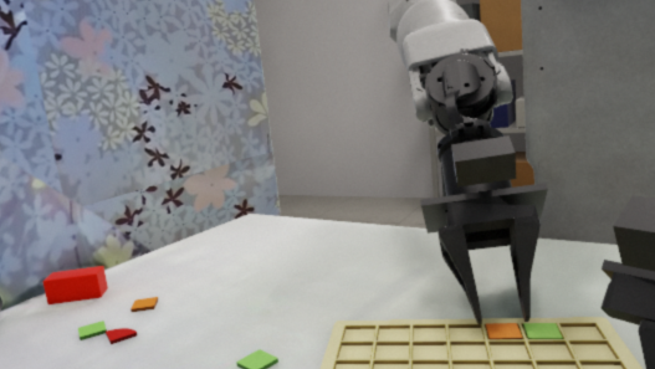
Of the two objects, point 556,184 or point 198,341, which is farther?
point 556,184

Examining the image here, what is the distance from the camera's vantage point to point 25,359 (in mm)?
493

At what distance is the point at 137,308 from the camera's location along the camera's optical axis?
22.55 inches

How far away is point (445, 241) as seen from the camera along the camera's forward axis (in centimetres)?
44.9

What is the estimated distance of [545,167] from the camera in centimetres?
74.5

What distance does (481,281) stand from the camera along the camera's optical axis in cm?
56.4

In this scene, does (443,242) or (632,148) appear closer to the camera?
(443,242)

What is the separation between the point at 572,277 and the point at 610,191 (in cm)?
21.9

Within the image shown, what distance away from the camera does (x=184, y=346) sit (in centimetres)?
48.9

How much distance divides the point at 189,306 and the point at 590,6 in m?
0.59

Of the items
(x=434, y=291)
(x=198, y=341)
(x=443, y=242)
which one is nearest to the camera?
(x=443, y=242)

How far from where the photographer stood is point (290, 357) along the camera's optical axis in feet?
1.48

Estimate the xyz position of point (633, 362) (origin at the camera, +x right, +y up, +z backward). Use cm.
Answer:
(21.3, -12.4, -38.6)

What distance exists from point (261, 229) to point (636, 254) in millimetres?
637

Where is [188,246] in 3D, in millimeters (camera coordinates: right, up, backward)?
(-203, -91, -787)

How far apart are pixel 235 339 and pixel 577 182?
49.9 cm

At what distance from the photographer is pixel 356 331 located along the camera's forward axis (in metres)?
0.48
